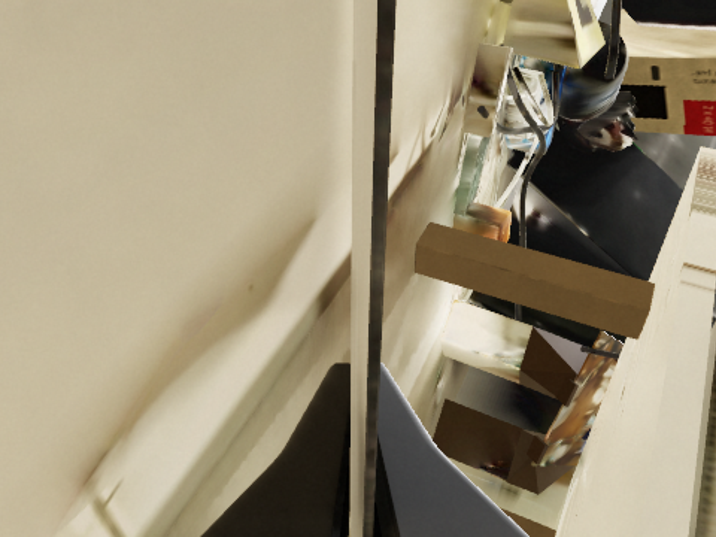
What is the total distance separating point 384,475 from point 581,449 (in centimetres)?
75.5

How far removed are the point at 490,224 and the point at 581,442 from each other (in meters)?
0.337

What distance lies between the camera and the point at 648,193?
83.0cm

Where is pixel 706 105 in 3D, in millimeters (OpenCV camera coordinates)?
(434, -203, 804)

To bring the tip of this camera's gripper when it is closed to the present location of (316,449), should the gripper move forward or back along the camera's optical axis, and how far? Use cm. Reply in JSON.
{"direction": "back", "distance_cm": 3.7}

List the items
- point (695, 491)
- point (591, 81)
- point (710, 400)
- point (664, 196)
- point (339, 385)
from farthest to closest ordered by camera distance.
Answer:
point (664, 196), point (591, 81), point (710, 400), point (695, 491), point (339, 385)

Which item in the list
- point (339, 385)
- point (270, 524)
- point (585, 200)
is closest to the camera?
point (270, 524)

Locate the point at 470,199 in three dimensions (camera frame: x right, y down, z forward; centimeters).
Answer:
(9.9, -6.1, 57.1)

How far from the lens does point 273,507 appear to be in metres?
0.067

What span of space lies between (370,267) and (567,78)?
0.675 meters

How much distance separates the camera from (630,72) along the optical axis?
825 millimetres

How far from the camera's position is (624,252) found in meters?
0.789

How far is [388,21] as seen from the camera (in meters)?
0.038

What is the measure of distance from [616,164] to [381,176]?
2.785 ft

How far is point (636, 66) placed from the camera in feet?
2.685

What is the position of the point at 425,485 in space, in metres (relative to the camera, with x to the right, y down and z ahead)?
(0.007, 0.024, 0.071)

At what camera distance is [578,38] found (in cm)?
49.2

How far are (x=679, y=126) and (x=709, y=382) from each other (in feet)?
2.126

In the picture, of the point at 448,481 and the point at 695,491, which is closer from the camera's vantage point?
the point at 448,481

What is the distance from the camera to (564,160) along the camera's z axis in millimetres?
784

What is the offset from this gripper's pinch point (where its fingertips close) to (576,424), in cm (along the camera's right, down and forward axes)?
(24.0, 15.0, 59.5)

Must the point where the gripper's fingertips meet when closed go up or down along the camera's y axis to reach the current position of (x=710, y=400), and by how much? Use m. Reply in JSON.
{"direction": "down", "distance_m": 0.034}

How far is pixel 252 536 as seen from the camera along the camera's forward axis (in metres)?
0.063

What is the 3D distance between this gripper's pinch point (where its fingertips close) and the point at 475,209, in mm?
481

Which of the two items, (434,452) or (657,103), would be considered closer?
(434,452)

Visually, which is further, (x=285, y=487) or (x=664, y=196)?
(x=664, y=196)

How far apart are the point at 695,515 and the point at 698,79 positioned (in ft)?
2.327
